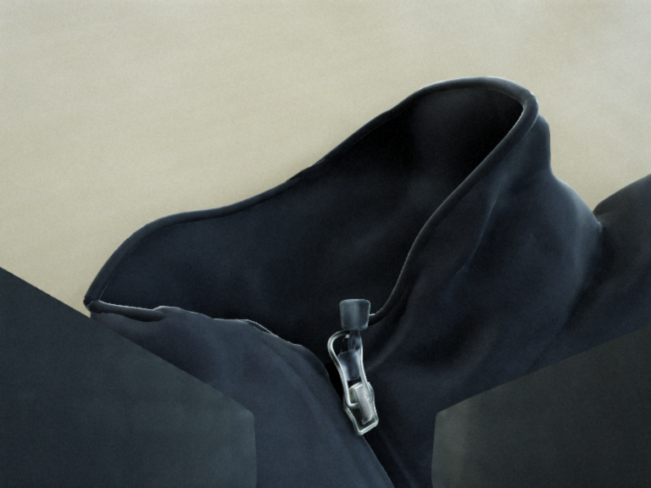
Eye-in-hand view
fingertip distance (point 321,447) = 7.3 centimeters
point 329,419 forward separation from the gripper tips along the approach axis = 6.2 centimeters
point 447,266 lateral position vs fingertips = right by 3.2 centimeters
